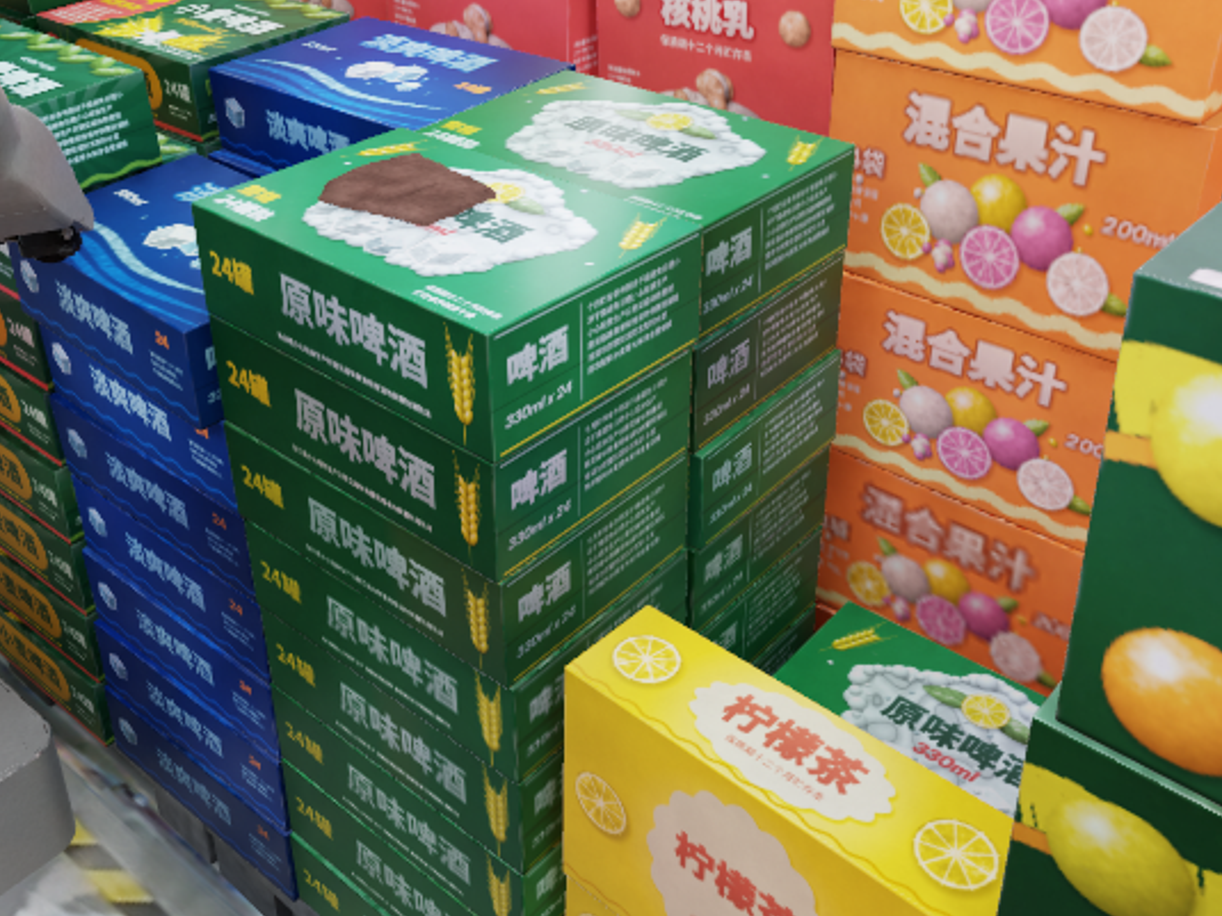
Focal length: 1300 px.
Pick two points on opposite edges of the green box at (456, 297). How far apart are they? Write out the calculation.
Actual size ≈ 46.6 cm
Edges: (192, 211), (661, 365)
Apparent size = √((661 - 192)² + (365 - 211)²) = 494 px
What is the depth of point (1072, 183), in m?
1.321
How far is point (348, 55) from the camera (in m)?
1.702
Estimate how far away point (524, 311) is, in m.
1.029
